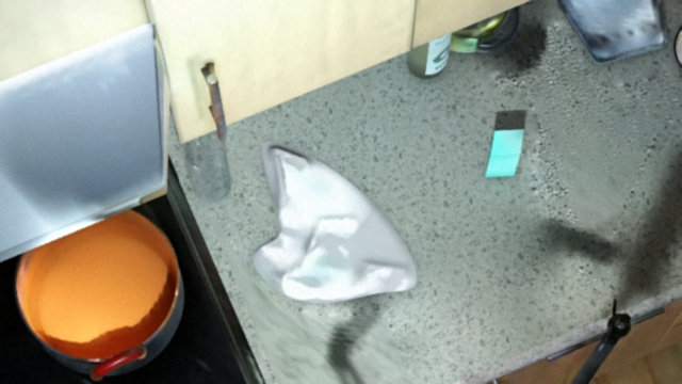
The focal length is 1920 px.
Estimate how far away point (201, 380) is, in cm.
282.5
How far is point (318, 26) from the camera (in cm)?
218.3
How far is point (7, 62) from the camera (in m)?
1.925
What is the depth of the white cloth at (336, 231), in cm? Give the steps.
Physical size ~ 19.9 cm
Edge pixels: (330, 302), (342, 177)
Size in the image = sqrt((342 - 330)**2 + (302 - 177)**2) = 126 px
Distance from the camera = focal length * physical size / size in the image = 1920 * 19.9 / 126 = 303.2 cm
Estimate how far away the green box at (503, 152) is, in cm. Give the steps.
Physical size ~ 4.8 cm
Edge pixels: (489, 150), (520, 155)
Size in the image = sqrt((520 - 489)**2 + (155 - 150)**2) = 31 px
Distance from the camera = focal length * physical size / size in the image = 1920 * 4.8 / 31 = 297.3 cm
